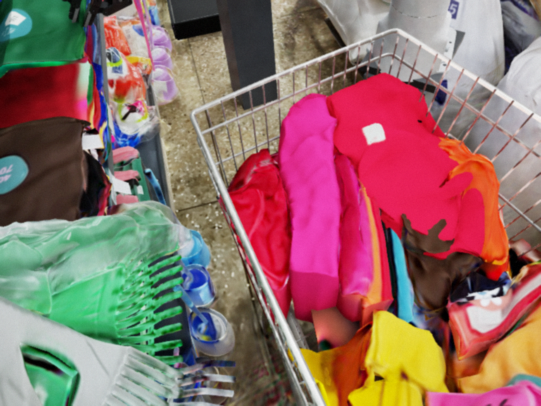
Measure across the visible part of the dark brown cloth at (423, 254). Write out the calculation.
Physical size ~ 10.7 cm
Opposite edges: (401, 231), (455, 288)
Apparent size = sqrt((455 - 401)**2 + (288 - 231)**2) = 79 px
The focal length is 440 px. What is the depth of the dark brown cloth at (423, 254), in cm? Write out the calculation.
Distance from the camera = focal length * physical size / apparent size = 440 * 10.7 / 79 = 59.6 cm
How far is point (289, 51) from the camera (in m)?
1.867
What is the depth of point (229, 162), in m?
1.546
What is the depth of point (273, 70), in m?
1.592
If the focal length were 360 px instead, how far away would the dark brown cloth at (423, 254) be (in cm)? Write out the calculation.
Distance from the camera = focal length * physical size / apparent size = 360 * 10.7 / 79 = 48.8 cm
